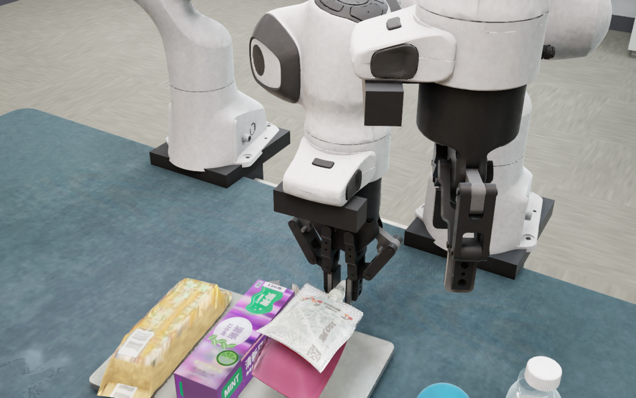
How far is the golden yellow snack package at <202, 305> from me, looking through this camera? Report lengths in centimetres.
Around 87.6 centimetres.

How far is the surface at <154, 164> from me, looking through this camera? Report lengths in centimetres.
Around 128.9 centimetres.

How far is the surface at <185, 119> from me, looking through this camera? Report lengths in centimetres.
Around 120.2 centimetres.

